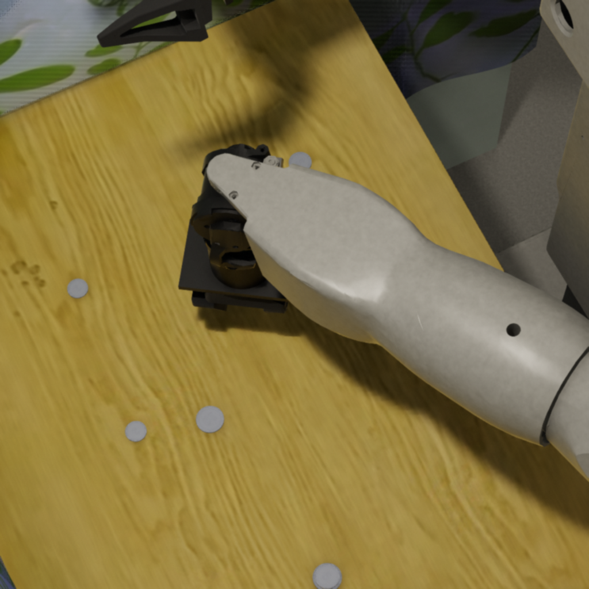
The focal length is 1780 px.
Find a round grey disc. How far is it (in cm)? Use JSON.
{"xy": [211, 417], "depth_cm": 160.8}
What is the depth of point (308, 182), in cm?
136.9
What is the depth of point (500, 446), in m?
1.595
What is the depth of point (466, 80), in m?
2.311
